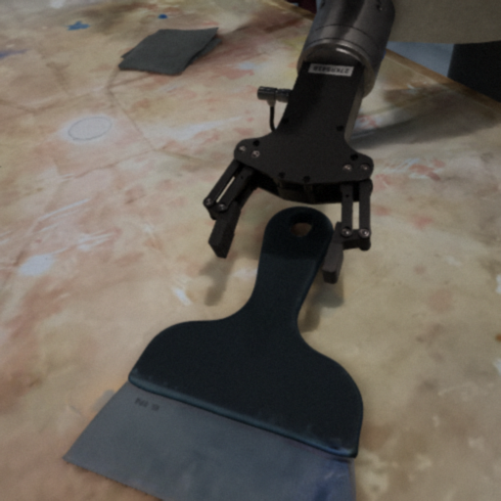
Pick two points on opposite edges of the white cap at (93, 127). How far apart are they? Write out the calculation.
Actual size ≈ 5.1 cm
Opposite edges: (67, 134), (111, 123)
Size in pixels = √((111 − 67)² + (134 − 123)²) = 45 px
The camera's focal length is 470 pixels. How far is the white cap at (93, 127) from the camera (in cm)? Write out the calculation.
Depth = focal length × actual size ÷ size in pixels = 470 × 5.1 ÷ 45 = 53.3 cm
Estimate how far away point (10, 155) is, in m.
0.519
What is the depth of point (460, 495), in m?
0.240
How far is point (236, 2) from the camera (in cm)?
82.0
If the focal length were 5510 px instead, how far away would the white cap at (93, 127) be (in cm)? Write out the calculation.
Depth = focal length × actual size ÷ size in pixels = 5510 × 5.1 ÷ 45 = 624.5 cm
